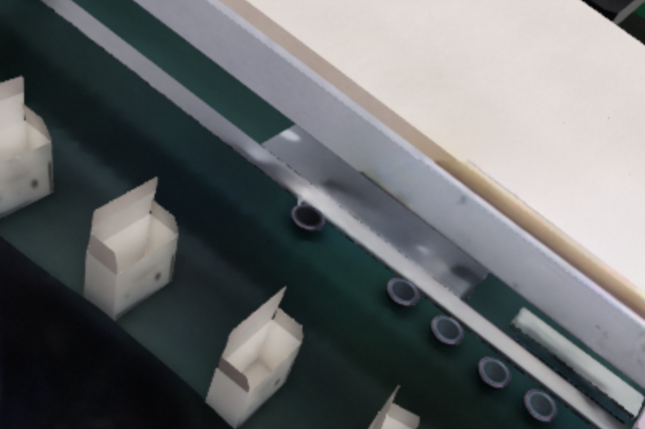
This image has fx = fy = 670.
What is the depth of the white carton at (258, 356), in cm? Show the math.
Real size: about 14.6 cm
Opposite edges: (209, 406), (294, 321)
Size in the image = sqrt((294 - 209)^2 + (406 - 321)^2) = 120 px
Distance from the camera = focal length * real size / size in the image = 670 * 14.6 / 120 = 81.5 cm
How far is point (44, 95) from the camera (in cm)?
104.5
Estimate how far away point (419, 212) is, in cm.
49.9
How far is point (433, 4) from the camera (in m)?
0.591
